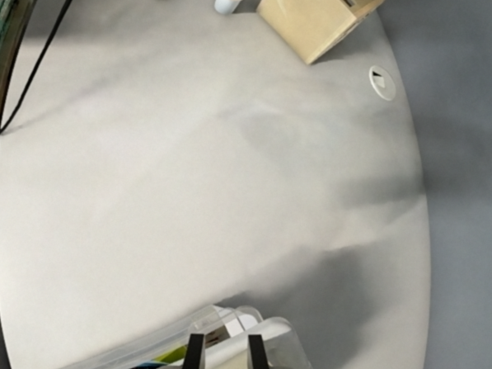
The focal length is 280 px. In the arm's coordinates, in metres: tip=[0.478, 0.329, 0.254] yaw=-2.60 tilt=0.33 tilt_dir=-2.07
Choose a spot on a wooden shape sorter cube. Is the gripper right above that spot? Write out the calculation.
Wooden shape sorter cube: at (305, 14)
Going straight down, the gripper lands at: (176, 277)
Error right in the picture ~ 0.174 m
Error up in the picture ~ 0.381 m
Picture right, in the arm's axes = (cos(yaw), sin(yaw)) = (cos(-2.60), sin(-2.60)) = (-0.857, -0.516)
Picture up, in the arm's axes = (-sin(yaw), cos(yaw)) = (0.516, -0.857)
Move = error right * picture right + error up * picture up = 0.174 * (-0.857, -0.516) + 0.381 * (0.516, -0.857) = (0.047, -0.416) m
New position = tip + move = (0.478, 0.329) + (0.047, -0.416) = (0.525, -0.087) m
Distance to move = sqrt(0.047**2 + (-0.416)**2) = 0.419 m
Lined up (within 0.02 m)? 0.419 >= 0.02, so no
